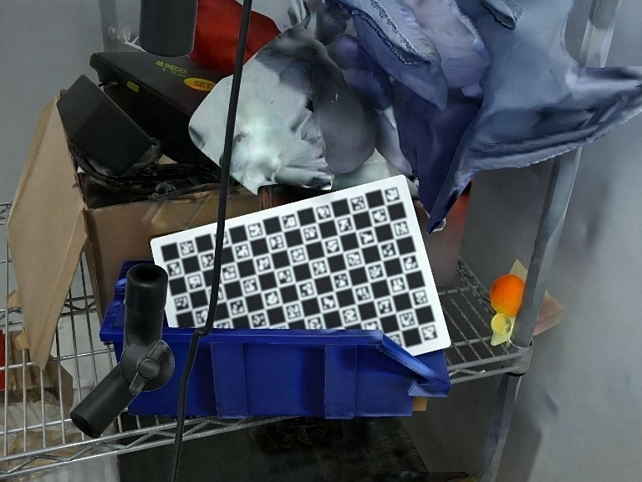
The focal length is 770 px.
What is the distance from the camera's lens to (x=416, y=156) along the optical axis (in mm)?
891

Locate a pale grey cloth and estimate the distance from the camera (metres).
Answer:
[298, 113], 0.860 metres

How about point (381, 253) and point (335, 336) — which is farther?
point (381, 253)

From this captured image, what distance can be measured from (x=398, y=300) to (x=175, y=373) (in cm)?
25.4

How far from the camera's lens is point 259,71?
2.872 feet

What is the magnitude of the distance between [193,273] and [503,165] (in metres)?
0.359

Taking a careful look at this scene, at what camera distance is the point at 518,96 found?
80.8 centimetres

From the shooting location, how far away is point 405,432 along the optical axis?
1.421 m

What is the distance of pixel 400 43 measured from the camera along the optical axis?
32.74 inches

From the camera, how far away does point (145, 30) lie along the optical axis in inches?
14.82

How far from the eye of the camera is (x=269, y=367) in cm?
81.0

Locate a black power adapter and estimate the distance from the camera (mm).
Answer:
(95, 122), 971 mm

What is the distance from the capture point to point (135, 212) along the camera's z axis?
866 mm

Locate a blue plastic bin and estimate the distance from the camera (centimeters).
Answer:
(343,378), 81.4 centimeters

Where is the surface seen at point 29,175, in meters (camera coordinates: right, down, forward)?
(-0.419, -0.094, 1.111)

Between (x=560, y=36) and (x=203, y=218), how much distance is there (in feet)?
1.441

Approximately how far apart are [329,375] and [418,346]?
10.7 centimetres

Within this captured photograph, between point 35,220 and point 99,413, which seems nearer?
point 99,413

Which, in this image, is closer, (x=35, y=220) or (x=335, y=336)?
(x=335, y=336)

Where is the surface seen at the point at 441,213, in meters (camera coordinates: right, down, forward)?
(0.131, -0.029, 0.837)
